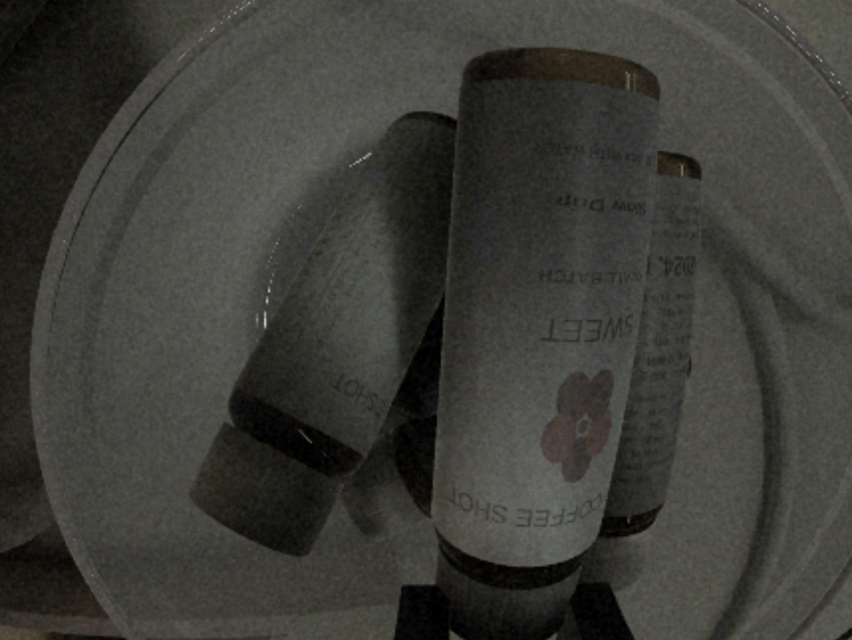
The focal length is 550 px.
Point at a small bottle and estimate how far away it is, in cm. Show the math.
Position in the image: (517, 481)
Endpoints: (443, 342), (633, 355)
Size in pixels = sqrt((633 - 443)^2 + (355 - 342)^2) = 190 px
Actual size ≈ 2.2 cm
Depth = focal length * actual size / size in pixels = 550 * 2.2 / 190 = 6.4 cm
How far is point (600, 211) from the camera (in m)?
0.053
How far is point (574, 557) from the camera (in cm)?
6.2
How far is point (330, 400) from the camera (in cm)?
7.4
